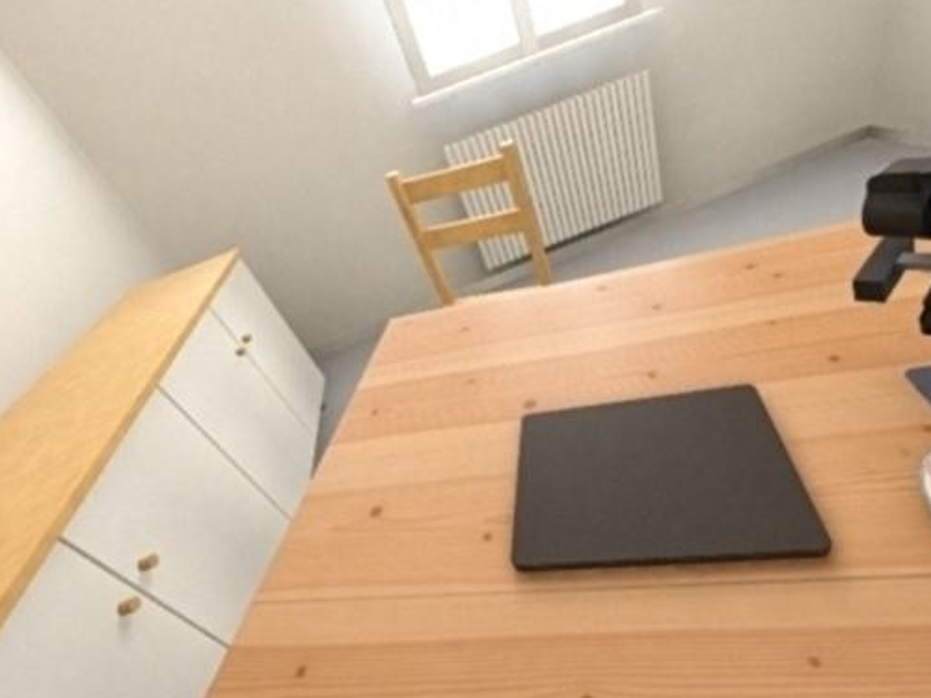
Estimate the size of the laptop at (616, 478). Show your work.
True span ≈ 30.4 cm
Endpoints: (516, 484), (796, 470)
Span in the image = √((796 - 516)² + (484 - 470)²) = 280 px
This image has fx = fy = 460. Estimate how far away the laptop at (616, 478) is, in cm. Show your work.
Distance = focal length · true span / span in the image = 460 · 30.4 / 280 = 49.9 cm
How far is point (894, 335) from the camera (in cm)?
58.6
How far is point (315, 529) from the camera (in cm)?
61.4
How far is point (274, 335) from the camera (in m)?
1.76
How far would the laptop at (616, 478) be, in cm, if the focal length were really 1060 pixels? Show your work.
Distance = focal length · true span / span in the image = 1060 · 30.4 / 280 = 115.1 cm
